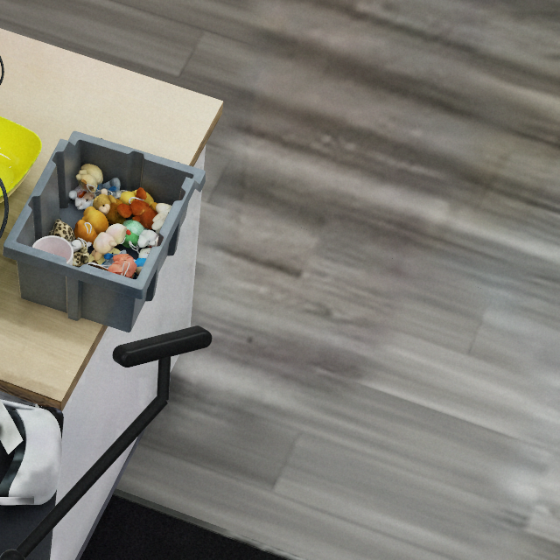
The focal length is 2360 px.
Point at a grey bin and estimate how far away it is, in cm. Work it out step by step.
Pixel: (52, 281)
Endpoints: (62, 311), (132, 147)
Size in pixels = √((132 − 62)² + (311 − 147)²) = 178 px
Real size ≈ 35.3 cm
Distance = focal length × real size / size in pixels = 2360 × 35.3 / 178 = 468.0 cm
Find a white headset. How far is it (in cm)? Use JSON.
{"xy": [37, 479], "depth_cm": 410.9}
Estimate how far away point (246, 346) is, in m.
5.471
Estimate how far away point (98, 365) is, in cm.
459.0
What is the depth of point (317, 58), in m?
6.049
